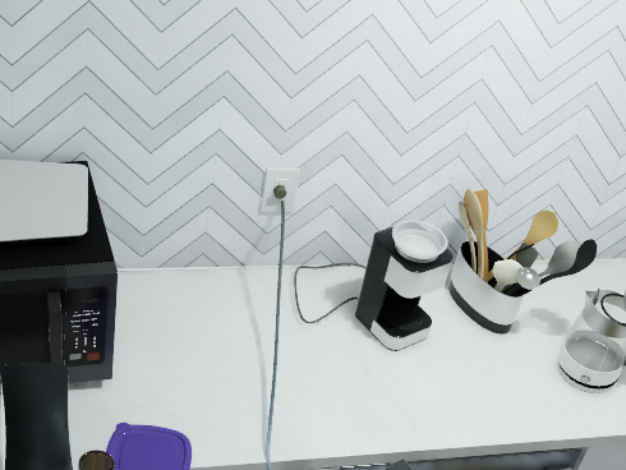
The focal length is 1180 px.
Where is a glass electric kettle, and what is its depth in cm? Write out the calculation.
Pixel: (590, 350)
Edge pixels: (591, 291), (621, 371)
Apparent size = sqrt((621 - 591)^2 + (371 - 291)^2) = 85 px
True size: about 21.3 cm
Distance = focal length * true size / apparent size = 1180 * 21.3 / 85 = 295.7 cm
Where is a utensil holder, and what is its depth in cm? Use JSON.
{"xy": [472, 276], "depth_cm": 290.1}
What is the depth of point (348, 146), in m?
2.754
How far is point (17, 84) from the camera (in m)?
2.428
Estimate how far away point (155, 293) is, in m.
2.814
